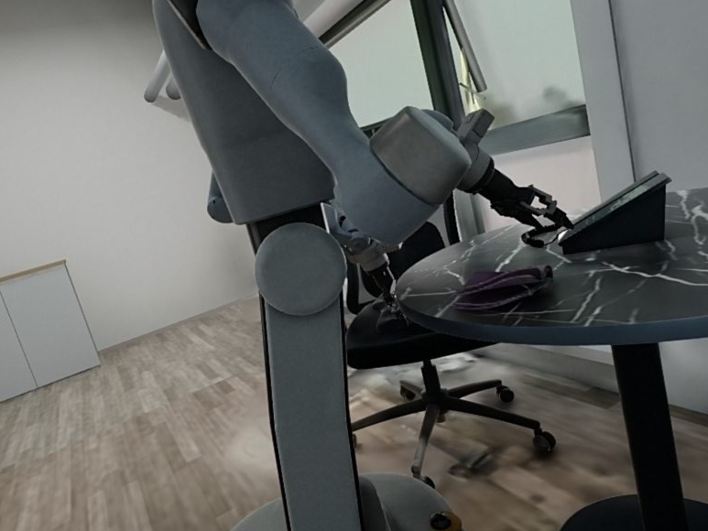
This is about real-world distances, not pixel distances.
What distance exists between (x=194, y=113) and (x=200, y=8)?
0.208 m

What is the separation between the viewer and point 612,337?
60.3 cm

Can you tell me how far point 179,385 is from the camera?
2.842 m

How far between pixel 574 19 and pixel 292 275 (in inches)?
50.31

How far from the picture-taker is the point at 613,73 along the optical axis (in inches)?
57.56

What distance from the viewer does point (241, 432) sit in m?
2.100

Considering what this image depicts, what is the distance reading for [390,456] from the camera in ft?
5.563

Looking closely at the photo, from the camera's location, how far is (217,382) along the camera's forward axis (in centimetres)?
275.4

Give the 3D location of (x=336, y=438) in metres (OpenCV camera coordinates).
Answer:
(-0.031, 0.289, 0.825)

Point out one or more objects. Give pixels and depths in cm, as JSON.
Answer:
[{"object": "chair", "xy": [404, 351], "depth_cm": 138.8}, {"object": "purple folded cloth", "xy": [492, 297], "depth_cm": 79.9}, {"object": "black desk phone", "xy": [601, 231], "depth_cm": 89.9}]

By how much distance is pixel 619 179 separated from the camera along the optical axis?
60.77 inches

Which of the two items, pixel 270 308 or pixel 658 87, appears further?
pixel 658 87

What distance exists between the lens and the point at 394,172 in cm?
43.5

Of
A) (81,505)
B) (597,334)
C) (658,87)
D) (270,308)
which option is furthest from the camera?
(81,505)

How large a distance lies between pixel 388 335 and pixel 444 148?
1.097m

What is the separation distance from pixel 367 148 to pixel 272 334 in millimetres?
417

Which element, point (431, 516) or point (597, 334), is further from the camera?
point (431, 516)

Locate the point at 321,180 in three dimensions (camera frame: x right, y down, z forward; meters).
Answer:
(-0.052, -0.133, 0.777)
